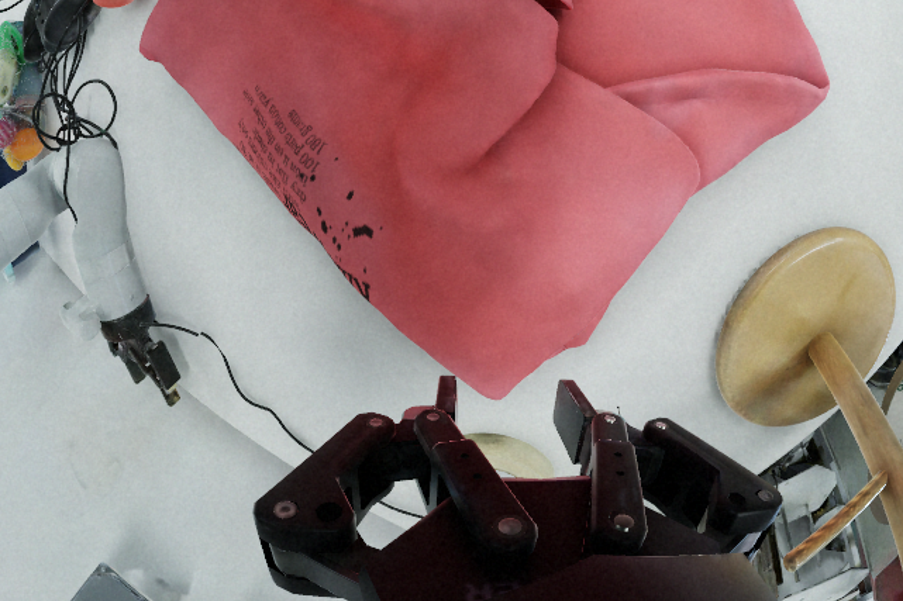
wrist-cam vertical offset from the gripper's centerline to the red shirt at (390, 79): 15.2 cm up
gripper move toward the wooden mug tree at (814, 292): 20.4 cm to the right; 5.0 cm up; 0.7 cm forward
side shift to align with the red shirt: 5.5 cm to the left
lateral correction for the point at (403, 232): 5.0 cm to the left
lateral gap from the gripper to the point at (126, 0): 29.7 cm to the left
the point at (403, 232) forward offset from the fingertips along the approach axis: 4.7 cm
